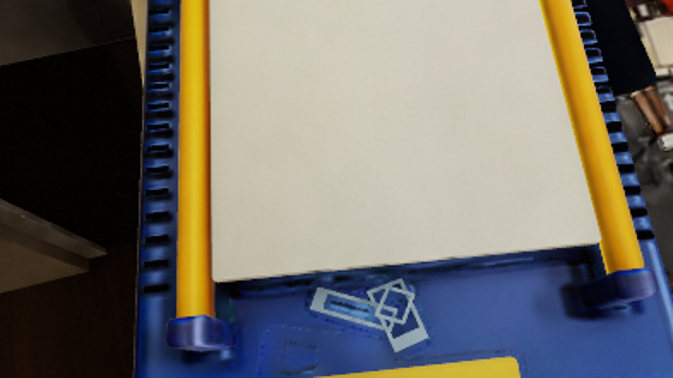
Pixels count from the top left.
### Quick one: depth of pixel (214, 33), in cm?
16.5 centimeters.

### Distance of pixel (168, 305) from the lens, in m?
0.154 meters.

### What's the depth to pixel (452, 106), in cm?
15.0 centimeters.

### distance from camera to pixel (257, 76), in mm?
158 millimeters.

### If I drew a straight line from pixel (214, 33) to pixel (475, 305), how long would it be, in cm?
12.2 centimeters.

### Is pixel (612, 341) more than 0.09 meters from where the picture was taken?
Yes.

